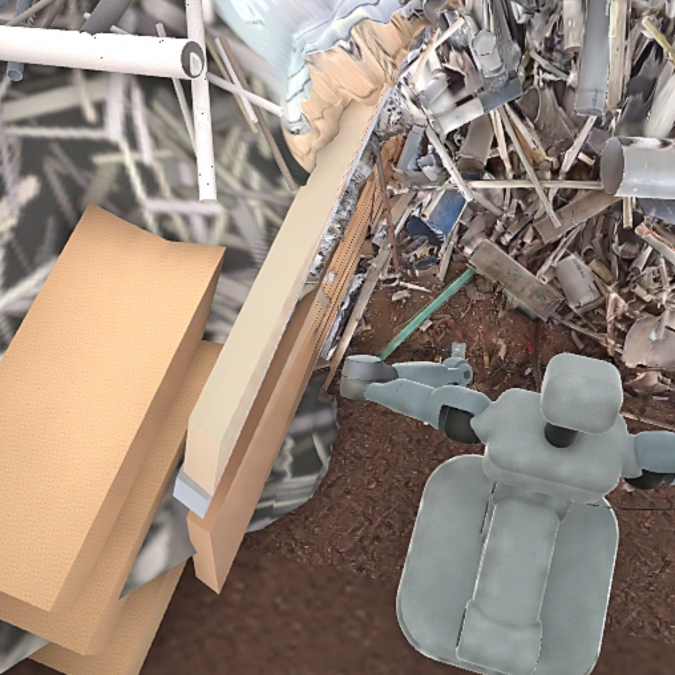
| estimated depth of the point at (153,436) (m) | 2.31 |
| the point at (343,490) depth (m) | 2.48 |
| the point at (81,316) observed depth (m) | 2.35 |
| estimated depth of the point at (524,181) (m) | 2.49 |
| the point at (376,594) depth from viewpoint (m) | 2.35 |
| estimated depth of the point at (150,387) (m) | 2.24 |
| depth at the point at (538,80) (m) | 2.51 |
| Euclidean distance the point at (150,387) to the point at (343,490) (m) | 0.72 |
